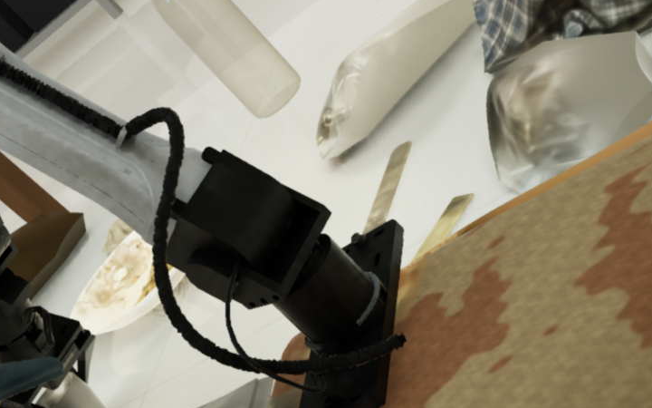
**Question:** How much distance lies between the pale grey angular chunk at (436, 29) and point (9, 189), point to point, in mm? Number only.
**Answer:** 854

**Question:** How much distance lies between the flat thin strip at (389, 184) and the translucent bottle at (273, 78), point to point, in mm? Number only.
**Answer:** 449

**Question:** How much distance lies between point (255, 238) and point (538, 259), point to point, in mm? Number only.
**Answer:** 187

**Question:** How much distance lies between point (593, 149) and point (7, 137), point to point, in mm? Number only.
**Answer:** 436

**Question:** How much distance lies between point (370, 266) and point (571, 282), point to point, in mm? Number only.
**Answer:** 195

